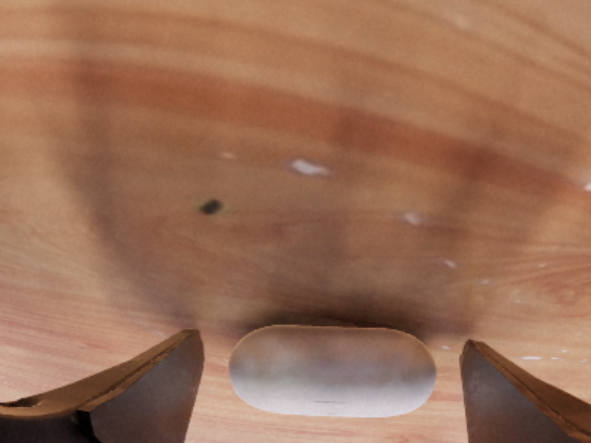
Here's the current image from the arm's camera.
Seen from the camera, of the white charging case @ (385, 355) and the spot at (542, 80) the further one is the white charging case @ (385, 355).
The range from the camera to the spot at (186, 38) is 2.7 inches.
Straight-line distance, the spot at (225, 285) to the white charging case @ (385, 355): 2.0 inches.
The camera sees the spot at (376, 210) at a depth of 3.9 inches.
